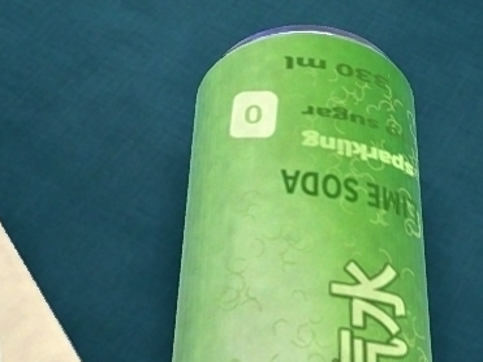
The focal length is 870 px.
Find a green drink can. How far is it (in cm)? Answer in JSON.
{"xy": [263, 319], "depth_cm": 16.7}
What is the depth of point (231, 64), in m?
0.21
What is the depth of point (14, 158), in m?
0.25
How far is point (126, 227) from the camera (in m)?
0.24
